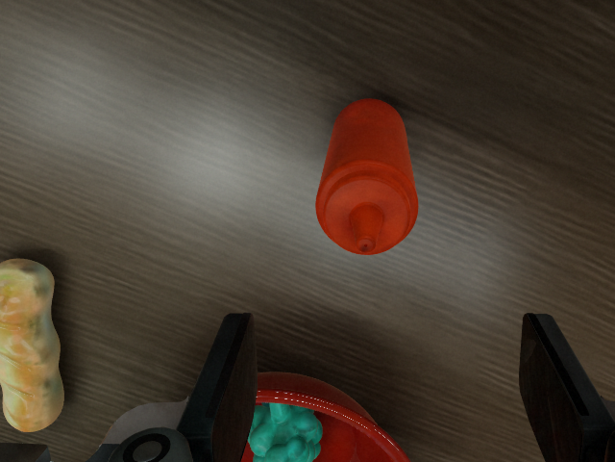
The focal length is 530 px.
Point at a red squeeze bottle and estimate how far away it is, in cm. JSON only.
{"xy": [378, 199], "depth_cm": 16.8}
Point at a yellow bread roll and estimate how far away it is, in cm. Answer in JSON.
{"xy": [4, 304], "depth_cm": 25.7}
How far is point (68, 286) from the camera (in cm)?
28.2
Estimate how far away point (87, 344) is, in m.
0.295
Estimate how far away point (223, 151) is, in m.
0.258
